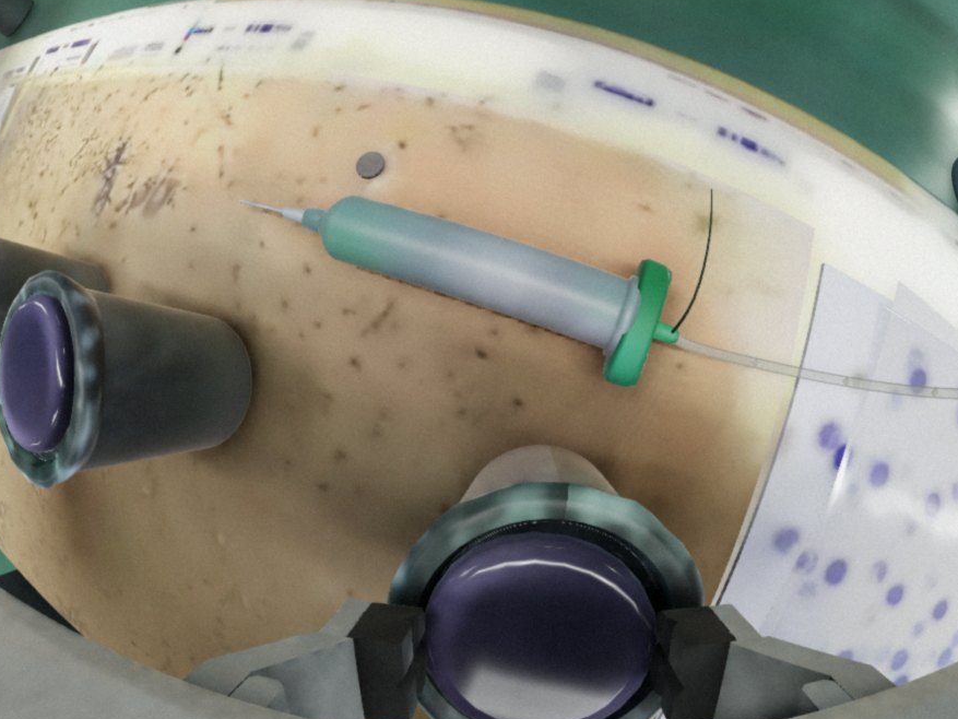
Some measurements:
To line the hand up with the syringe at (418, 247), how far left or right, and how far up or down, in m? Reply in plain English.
I'd say 0.040 meters left and 0.098 meters up.
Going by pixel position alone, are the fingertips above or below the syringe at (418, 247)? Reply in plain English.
The fingertips appear below the syringe at (418, 247) in the image.
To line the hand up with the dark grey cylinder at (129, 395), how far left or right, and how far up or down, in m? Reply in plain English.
I'd say 0.121 meters left and 0.048 meters up.
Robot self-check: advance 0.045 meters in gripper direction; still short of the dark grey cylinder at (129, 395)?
Nope
